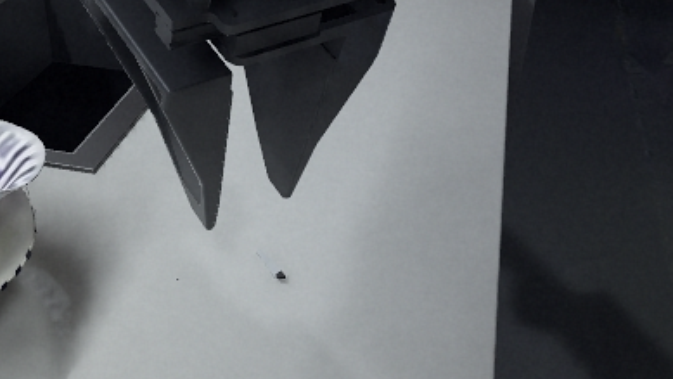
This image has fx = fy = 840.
Depth estimate for the spot at (134, 227), please. Answer in metres.
=> 0.383 m.
What depth would a depth sensor at the camera report for the spot at (125, 102)? Answer in metres.
=> 0.477 m.
I need to know which of the spot at (461, 26) and the spot at (314, 353) is farther from the camera.
=> The spot at (461, 26).
Let me know the depth of the spot at (137, 191). Answer in metres.
=> 0.408 m.
How far from the camera would you say the spot at (134, 289) is? Answer in metres.
=> 0.347 m.
The spot at (134, 289) and the spot at (134, 227): distance? Answer in metres.
=> 0.044 m.
